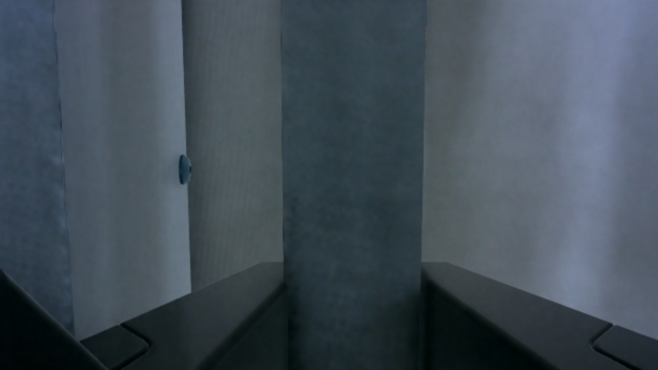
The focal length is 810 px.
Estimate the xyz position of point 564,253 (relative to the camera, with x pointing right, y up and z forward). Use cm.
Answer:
(5.1, -1.5, 17.4)

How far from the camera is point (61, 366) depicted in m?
0.033

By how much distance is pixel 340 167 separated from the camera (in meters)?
0.082

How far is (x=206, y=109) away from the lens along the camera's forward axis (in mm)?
168

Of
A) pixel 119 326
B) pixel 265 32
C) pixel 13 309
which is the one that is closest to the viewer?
pixel 13 309

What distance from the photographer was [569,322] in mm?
67

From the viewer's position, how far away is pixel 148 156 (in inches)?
4.82

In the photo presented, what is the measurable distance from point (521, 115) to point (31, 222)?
113 mm

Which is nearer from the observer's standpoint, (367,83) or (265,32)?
(367,83)

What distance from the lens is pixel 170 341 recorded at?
61 mm

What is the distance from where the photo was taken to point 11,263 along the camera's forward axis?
84 millimetres

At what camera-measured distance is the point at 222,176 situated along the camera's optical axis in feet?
0.560

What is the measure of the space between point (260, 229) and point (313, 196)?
9.1cm

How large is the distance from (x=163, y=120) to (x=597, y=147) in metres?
0.092

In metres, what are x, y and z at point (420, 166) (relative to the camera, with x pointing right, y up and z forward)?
(0.009, 0.002, 0.083)

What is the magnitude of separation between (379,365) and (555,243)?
3.85 inches

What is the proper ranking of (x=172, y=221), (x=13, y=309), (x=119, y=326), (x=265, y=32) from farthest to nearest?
(x=265, y=32)
(x=172, y=221)
(x=119, y=326)
(x=13, y=309)

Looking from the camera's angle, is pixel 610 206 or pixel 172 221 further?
pixel 610 206

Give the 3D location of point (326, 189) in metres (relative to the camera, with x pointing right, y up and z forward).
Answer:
(0.000, 0.000, 0.083)

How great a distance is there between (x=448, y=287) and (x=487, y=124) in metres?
0.093

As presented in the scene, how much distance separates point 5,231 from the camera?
0.084 meters

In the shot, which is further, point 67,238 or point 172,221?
point 172,221

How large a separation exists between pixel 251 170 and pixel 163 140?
3.9 centimetres
